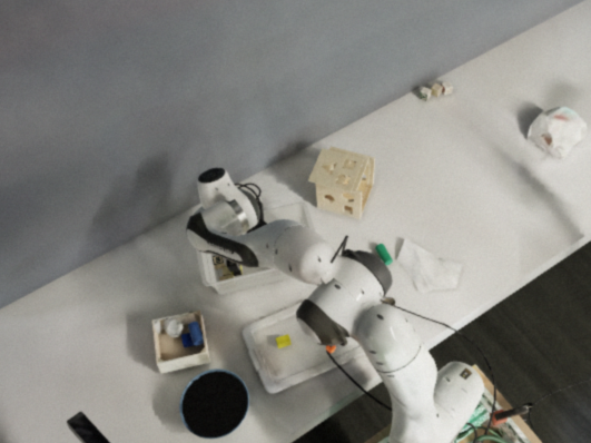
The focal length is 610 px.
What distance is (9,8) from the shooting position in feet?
3.903

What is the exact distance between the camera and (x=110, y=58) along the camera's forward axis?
138.9 cm

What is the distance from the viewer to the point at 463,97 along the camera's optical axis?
2.119 meters

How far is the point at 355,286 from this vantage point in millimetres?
1198

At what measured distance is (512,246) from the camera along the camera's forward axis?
1787mm

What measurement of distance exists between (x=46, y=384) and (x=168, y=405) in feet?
1.131

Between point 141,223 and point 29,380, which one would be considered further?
point 141,223

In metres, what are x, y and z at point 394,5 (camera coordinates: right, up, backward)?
(0.289, 0.630, -1.774)

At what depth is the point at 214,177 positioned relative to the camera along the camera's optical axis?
4.859 feet

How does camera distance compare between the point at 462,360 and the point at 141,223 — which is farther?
the point at 462,360

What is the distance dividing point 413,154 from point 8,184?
3.929 feet

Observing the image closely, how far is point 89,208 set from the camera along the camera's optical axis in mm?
1696

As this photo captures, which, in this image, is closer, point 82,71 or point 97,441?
point 97,441

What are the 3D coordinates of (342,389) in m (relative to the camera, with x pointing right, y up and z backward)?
(0.123, -0.440, -1.594)

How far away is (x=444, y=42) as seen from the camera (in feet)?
6.709

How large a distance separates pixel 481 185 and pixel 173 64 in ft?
3.328

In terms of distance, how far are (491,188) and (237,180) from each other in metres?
0.806
